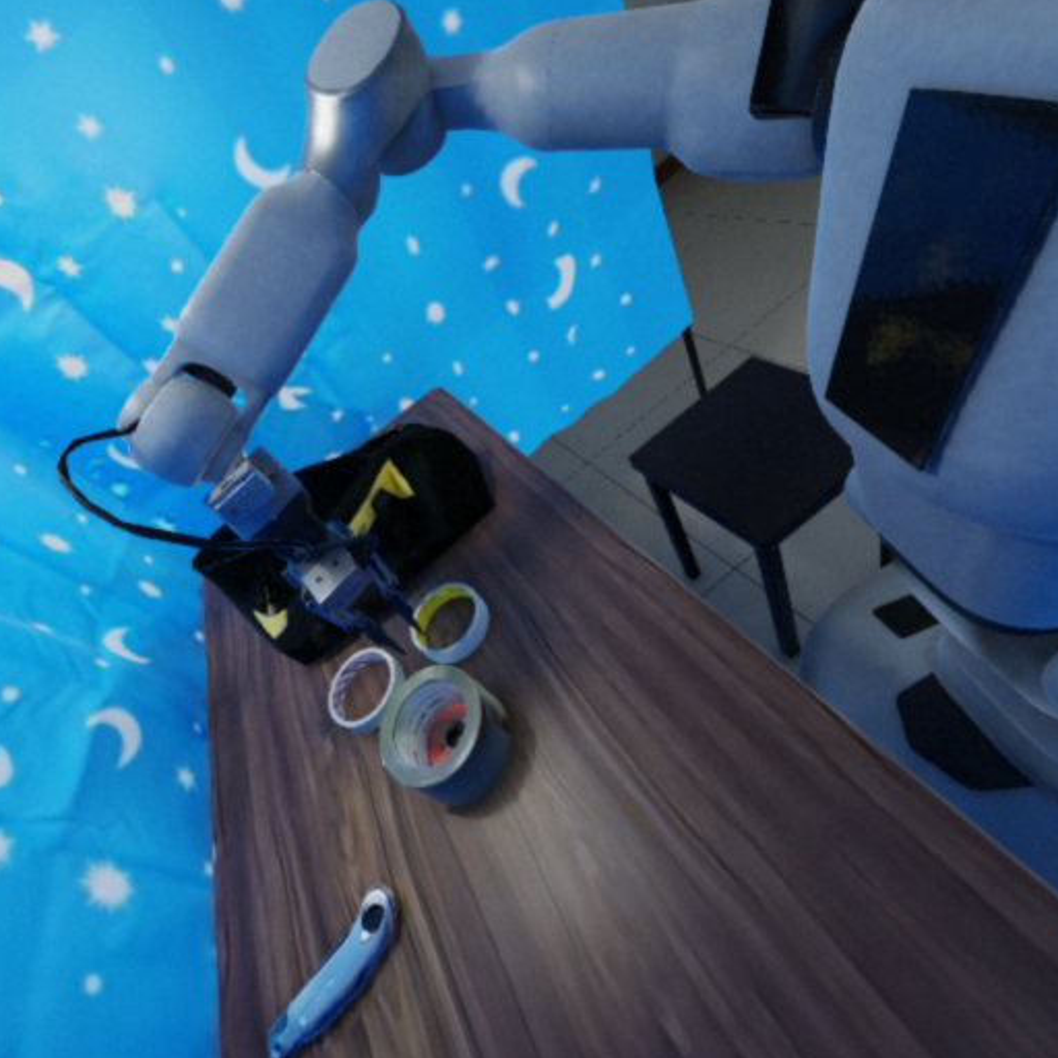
The real width of the clear packing tape roll @ (414, 771) is roughly 5.1 inches.
The utility knife lies at roughly 17.9 inches from the camera.
Out of the stool and the white tape roll @ (472, 643), the one further from the camera is the stool.
